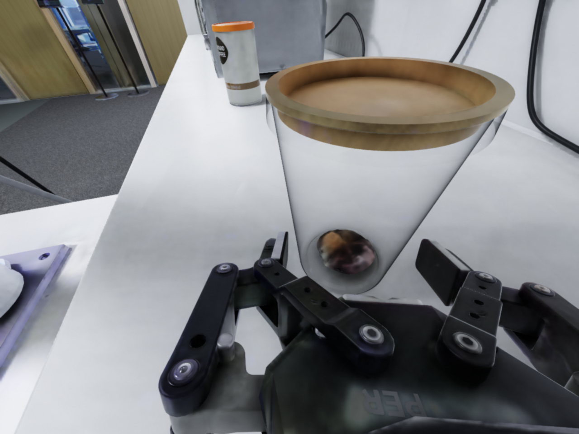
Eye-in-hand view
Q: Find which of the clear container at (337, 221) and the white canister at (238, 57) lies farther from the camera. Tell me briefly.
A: The white canister, by depth.
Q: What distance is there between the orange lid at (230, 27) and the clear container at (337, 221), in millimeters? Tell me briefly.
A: About 444 millimeters.
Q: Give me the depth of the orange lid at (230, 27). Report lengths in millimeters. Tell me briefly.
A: I'd say 385 millimeters.
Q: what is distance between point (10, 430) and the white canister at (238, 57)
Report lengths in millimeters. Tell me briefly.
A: About 606 millimeters apart.
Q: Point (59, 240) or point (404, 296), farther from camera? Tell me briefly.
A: Point (59, 240) sits farther back.
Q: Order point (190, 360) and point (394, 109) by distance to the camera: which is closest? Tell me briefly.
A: I'd say point (190, 360).
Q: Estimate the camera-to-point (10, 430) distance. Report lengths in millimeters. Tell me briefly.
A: Roughly 261 millimeters from the viewpoint.
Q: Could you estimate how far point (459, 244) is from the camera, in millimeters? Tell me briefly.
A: I'd estimate 199 millimeters.
